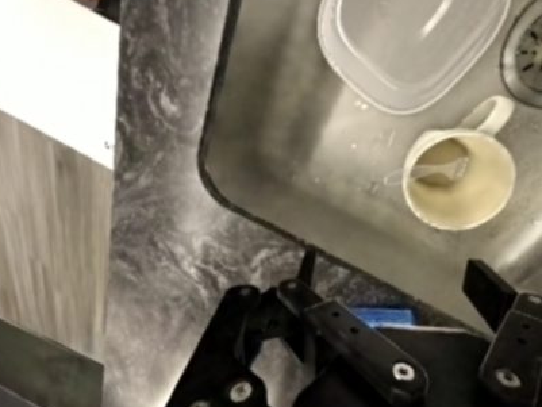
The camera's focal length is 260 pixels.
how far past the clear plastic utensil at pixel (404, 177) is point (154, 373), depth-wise 24.8 centimeters
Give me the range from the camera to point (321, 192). 35.5 centimeters
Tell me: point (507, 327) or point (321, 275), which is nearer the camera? point (507, 327)
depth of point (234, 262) 29.6 centimeters
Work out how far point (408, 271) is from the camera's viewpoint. 27.2 centimeters
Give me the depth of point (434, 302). 23.9 centimeters
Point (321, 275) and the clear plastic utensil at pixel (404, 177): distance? 12.5 centimeters
